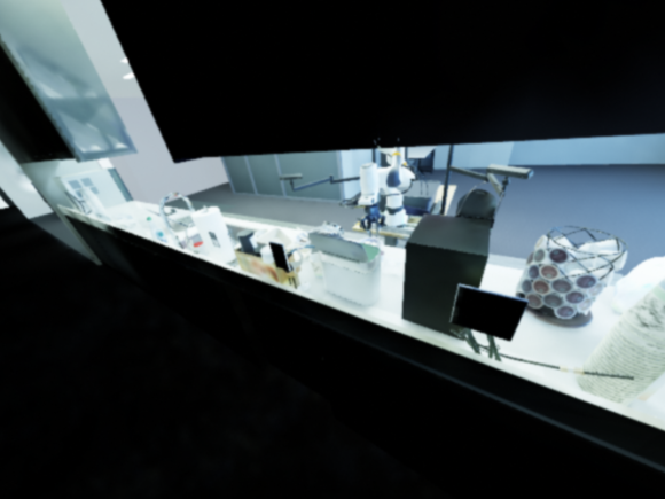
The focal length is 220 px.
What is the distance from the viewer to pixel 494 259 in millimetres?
2394

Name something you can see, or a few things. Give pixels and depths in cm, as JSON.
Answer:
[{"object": "coffee pod carousel", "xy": [574, 299], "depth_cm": 66.6}, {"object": "lidded canister box", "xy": [343, 266], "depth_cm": 83.9}]

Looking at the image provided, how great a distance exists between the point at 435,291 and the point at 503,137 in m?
0.465

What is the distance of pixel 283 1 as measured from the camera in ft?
1.233

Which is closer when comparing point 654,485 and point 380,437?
point 654,485

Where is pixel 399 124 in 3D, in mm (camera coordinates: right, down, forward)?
(119, -222, 383)

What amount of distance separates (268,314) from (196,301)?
769mm

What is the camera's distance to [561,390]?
48.3cm

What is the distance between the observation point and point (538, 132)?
0.304 meters

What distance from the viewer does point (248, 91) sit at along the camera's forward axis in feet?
1.649

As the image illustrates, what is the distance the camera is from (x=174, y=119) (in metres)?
0.691

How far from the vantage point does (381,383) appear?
2.805 feet

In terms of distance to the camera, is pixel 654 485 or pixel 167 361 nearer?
pixel 654 485

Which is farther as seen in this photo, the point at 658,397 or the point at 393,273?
the point at 393,273

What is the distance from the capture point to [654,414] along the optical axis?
1.681ft

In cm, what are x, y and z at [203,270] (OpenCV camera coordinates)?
(-72.4, 11.5, 122.9)

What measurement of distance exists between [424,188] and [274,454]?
2.024m

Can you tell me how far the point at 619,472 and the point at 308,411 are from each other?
1.275m
